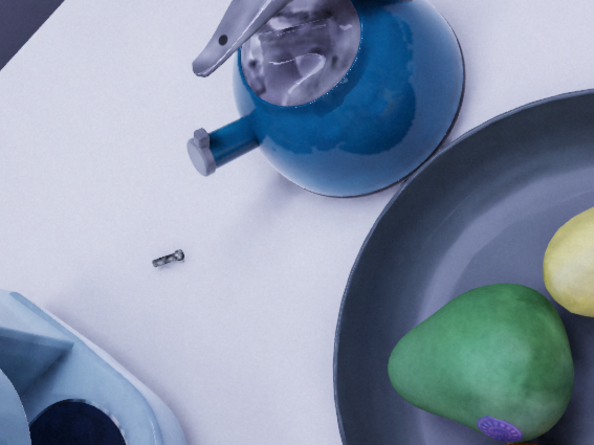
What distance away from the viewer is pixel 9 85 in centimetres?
70.8

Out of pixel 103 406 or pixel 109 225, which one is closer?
pixel 103 406

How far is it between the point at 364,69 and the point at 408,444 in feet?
0.603

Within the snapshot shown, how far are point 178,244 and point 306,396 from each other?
12.5 cm

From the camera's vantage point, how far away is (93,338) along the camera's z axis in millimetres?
621

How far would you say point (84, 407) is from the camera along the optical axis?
55.7 centimetres

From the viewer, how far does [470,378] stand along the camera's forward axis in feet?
1.465

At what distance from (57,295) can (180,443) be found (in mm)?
143

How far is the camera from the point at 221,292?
23.12 inches

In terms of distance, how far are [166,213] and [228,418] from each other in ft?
0.433

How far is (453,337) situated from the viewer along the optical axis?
452 mm

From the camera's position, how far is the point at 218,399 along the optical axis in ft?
1.876

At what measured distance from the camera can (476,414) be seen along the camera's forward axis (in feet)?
1.485

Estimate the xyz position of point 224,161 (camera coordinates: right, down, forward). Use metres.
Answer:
(-0.038, -0.032, 0.534)

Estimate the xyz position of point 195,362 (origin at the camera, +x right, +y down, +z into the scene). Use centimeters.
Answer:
(-5.8, 8.0, 58.4)

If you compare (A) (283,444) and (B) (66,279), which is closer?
(A) (283,444)
